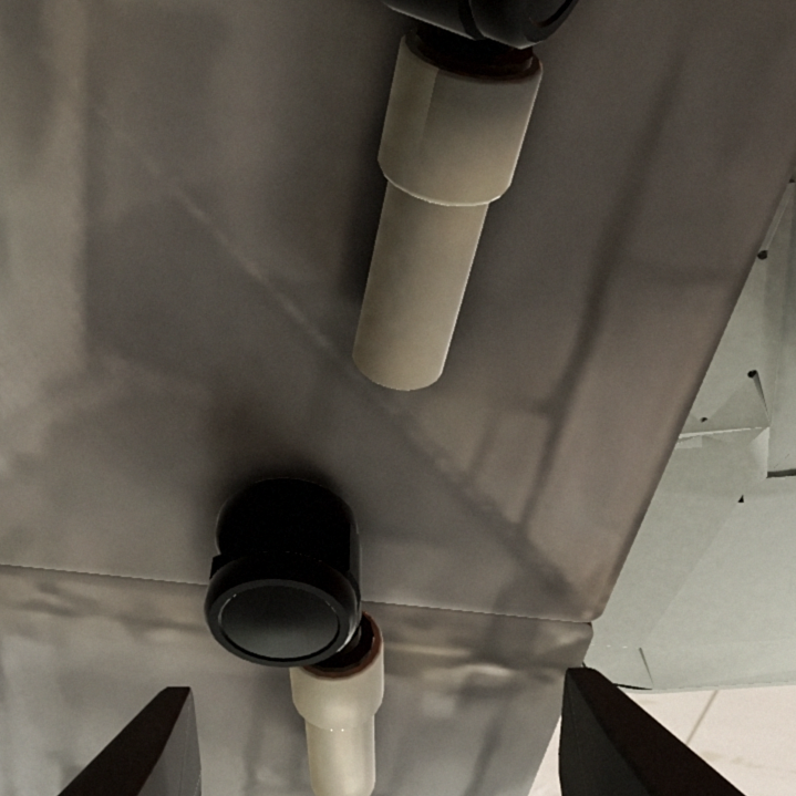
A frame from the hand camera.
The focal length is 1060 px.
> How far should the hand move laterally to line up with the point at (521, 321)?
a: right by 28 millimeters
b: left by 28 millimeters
a
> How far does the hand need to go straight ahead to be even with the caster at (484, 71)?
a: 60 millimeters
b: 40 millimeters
a
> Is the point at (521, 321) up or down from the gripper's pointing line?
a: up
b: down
a
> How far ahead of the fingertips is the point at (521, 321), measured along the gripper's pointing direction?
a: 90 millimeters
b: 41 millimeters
a
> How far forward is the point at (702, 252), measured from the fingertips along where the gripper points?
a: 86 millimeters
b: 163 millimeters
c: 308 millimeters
a
